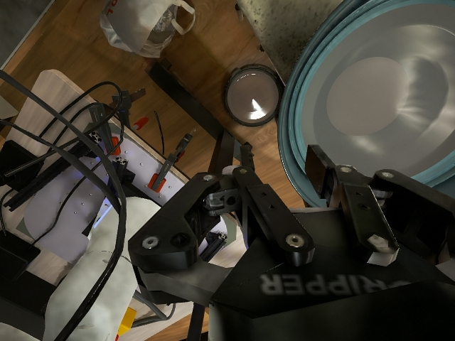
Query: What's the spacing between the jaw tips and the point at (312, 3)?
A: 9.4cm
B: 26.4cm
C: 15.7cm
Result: B
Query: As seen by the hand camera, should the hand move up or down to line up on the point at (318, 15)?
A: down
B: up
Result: B
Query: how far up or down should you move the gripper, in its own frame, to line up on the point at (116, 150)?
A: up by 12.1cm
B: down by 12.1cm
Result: B
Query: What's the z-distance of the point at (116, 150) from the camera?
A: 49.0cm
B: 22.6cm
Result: A
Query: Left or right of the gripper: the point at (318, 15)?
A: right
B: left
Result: A
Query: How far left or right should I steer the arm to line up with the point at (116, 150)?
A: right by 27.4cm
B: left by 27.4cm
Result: B
